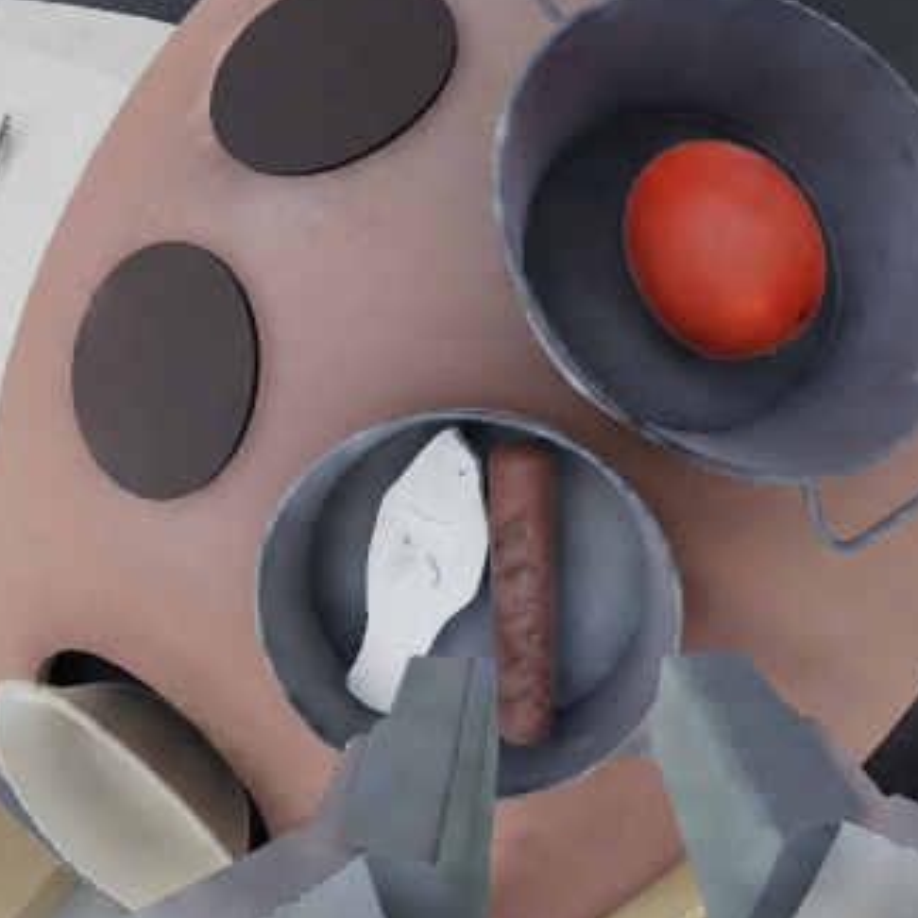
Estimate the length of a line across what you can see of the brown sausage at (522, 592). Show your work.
True size ≈ 1.9 cm
Edges: (490, 592), (554, 592)
Size in pixels = 554 - 490 = 64 px
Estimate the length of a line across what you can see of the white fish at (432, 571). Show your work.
True size ≈ 3.4 cm
Edges: (368, 557), (478, 581)
Size in pixels = sqrt((478 - 368)^2 + (581 - 557)^2) = 113 px
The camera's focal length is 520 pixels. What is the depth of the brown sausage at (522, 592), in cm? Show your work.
Depth = focal length * true size / size in pixels = 520 * 1.9 / 64 = 15.4 cm
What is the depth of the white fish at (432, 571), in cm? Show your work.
Depth = focal length * true size / size in pixels = 520 * 3.4 / 113 = 15.6 cm
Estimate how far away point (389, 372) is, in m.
0.160
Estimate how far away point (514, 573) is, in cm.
14.5
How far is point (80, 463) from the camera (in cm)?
16.5
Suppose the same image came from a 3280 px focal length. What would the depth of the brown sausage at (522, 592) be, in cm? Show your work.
Depth = focal length * true size / size in pixels = 3280 * 1.9 / 64 = 97.4 cm
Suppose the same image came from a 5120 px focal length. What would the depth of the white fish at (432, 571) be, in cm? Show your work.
Depth = focal length * true size / size in pixels = 5120 * 3.4 / 113 = 154.1 cm
